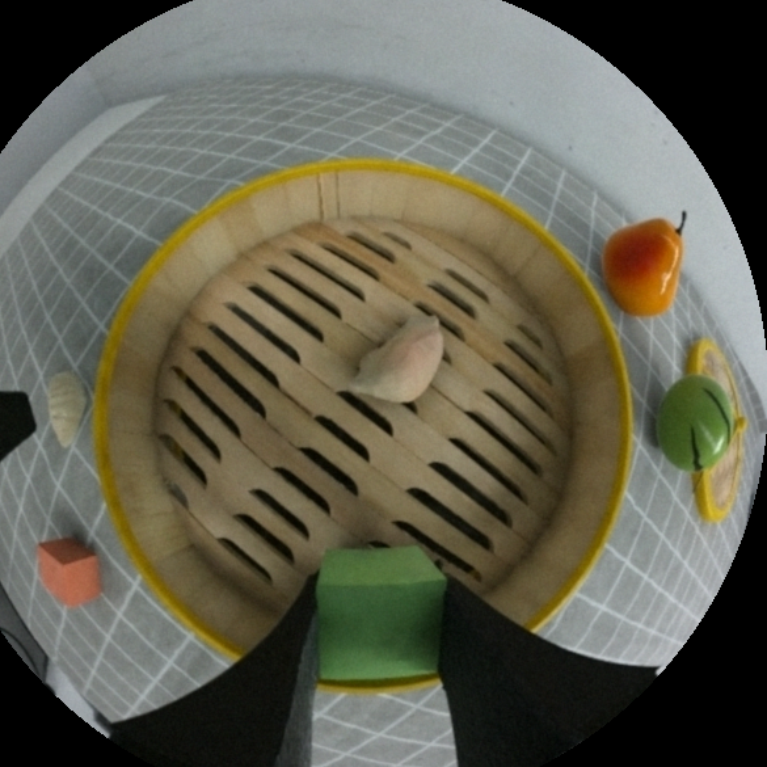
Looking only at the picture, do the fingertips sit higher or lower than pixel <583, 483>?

lower

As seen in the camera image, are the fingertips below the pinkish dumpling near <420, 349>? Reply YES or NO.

YES

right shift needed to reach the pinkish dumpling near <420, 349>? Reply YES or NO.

YES

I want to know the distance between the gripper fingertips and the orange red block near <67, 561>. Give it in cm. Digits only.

18.7

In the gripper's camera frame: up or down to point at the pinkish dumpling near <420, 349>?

up

